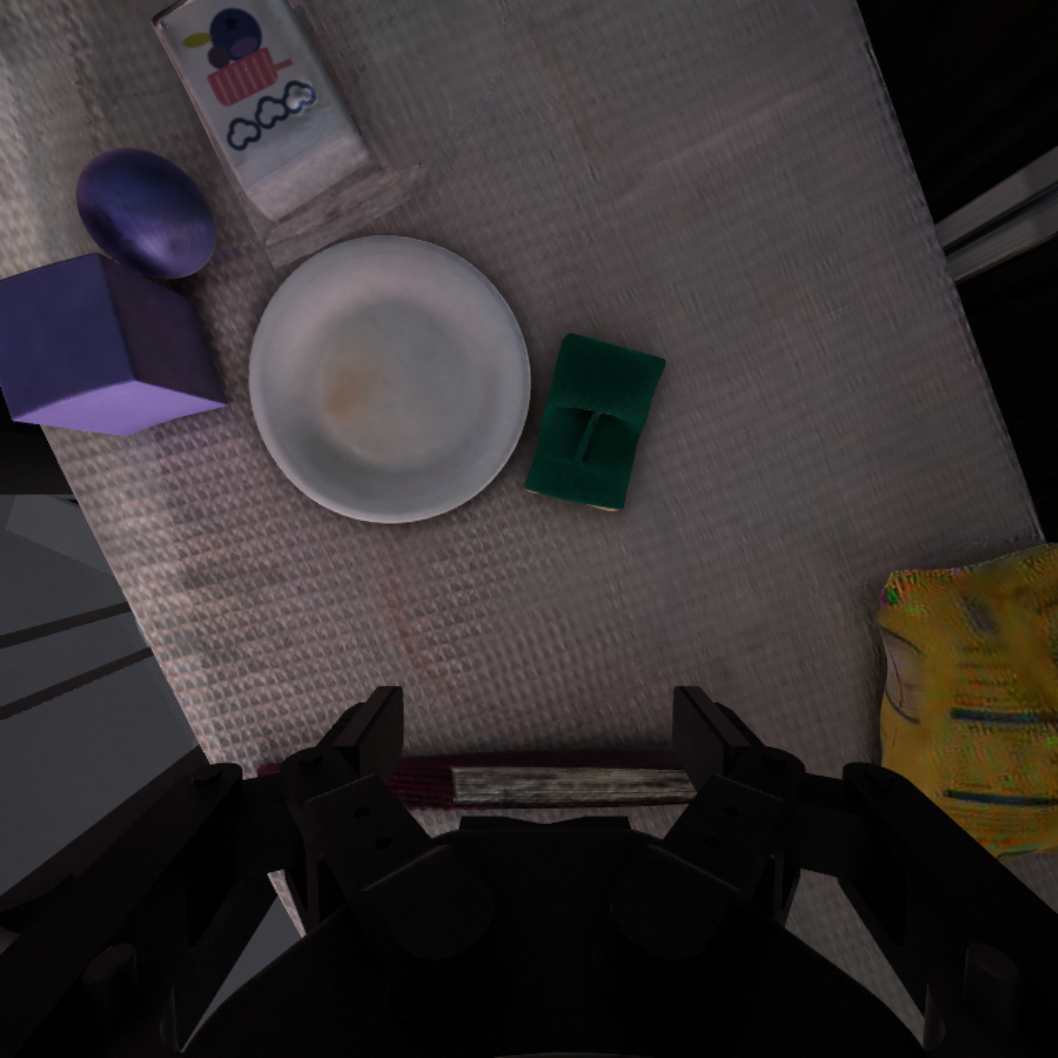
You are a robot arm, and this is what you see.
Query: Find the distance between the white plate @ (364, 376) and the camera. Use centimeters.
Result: Its depth is about 29.8 centimeters.
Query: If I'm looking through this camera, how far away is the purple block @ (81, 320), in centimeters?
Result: The depth is 23.1 centimeters.
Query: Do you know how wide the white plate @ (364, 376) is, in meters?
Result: Close to 0.177 meters.
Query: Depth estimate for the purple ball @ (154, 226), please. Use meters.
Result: It's roughly 0.245 meters from the lens.
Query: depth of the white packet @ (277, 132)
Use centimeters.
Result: About 26.1 centimeters.
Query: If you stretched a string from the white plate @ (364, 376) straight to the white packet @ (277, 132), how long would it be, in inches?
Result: roughly 5.3 inches
